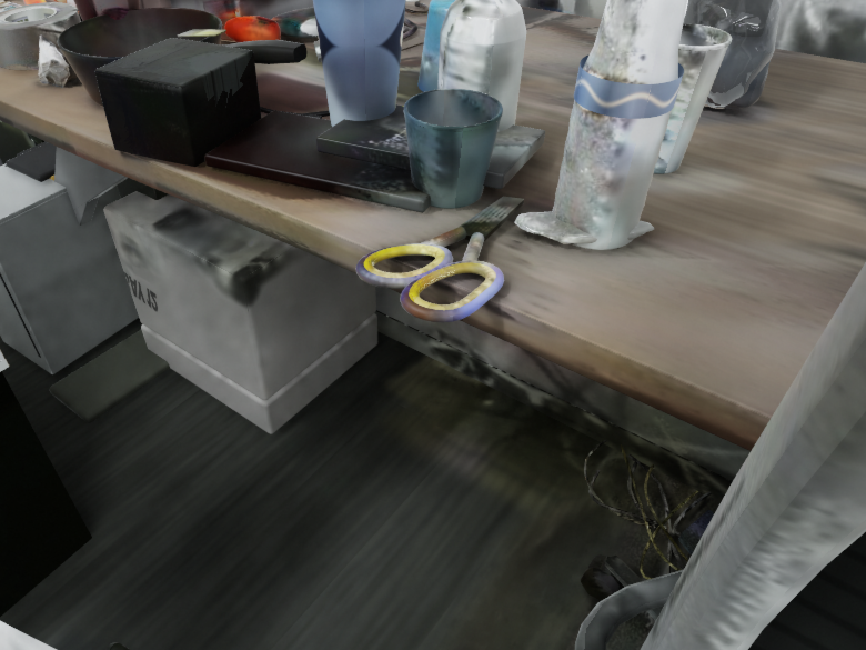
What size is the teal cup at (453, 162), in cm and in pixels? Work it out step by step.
Physical size ~ 9.7 cm
Endpoints: (453, 88), (453, 208)
Size in the image = 208 - 88 = 120 px
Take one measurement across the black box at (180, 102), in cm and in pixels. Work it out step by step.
Physical size ~ 14.3 cm
Endpoints: (107, 121), (257, 83)
Size in the image = sqrt((257 - 107)**2 + (121 - 83)**2) = 155 px
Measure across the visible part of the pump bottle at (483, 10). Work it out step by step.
Physical size ~ 6.0 cm
Endpoints: (449, 6), (524, 15)
Size in the image = sqrt((524 - 449)**2 + (15 - 6)**2) = 76 px
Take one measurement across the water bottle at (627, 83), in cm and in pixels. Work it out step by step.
Physical size ~ 6.3 cm
Endpoints: (578, 70), (676, 97)
Size in the image = sqrt((676 - 578)**2 + (97 - 70)**2) = 102 px
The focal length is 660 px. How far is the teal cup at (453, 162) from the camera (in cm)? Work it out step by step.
Depth = focal length * physical size / size in the image = 660 * 9.7 / 120 = 53.3 cm
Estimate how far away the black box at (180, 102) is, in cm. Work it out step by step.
Depth = focal length * physical size / size in the image = 660 * 14.3 / 155 = 60.9 cm
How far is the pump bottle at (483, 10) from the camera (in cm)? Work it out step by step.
Depth = focal length * physical size / size in the image = 660 * 6.0 / 76 = 52.1 cm
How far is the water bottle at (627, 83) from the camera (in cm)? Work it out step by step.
Depth = focal length * physical size / size in the image = 660 * 6.3 / 102 = 40.8 cm
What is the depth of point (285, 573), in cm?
114.0
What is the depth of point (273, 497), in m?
1.259
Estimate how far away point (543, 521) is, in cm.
120.0
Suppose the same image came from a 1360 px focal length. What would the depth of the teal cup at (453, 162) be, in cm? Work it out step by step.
Depth = focal length * physical size / size in the image = 1360 * 9.7 / 120 = 109.9 cm
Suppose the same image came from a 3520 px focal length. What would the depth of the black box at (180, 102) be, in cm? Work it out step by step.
Depth = focal length * physical size / size in the image = 3520 * 14.3 / 155 = 324.7 cm
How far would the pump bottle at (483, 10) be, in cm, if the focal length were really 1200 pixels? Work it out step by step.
Depth = focal length * physical size / size in the image = 1200 * 6.0 / 76 = 94.7 cm
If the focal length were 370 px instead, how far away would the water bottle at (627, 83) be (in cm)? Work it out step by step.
Depth = focal length * physical size / size in the image = 370 * 6.3 / 102 = 22.9 cm
